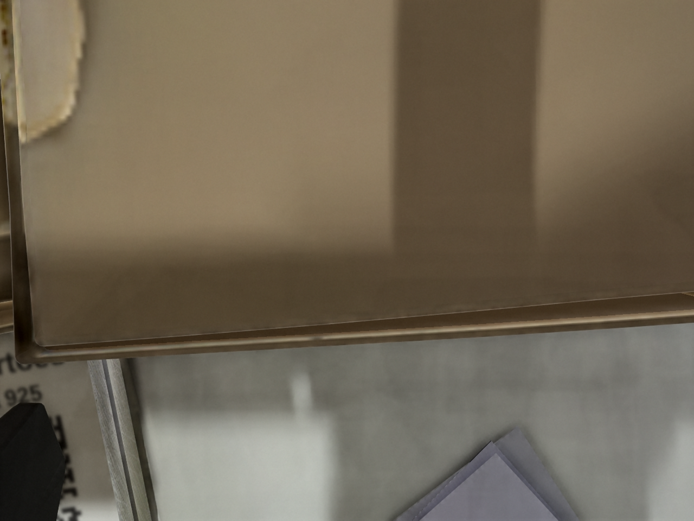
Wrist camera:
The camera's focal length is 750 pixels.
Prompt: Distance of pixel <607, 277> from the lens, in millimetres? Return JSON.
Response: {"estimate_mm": 80}

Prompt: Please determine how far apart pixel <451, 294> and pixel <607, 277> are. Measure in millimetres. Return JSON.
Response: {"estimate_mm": 17}

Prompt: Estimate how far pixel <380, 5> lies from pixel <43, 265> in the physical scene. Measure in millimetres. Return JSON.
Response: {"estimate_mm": 43}

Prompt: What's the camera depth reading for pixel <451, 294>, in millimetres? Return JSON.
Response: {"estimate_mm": 79}

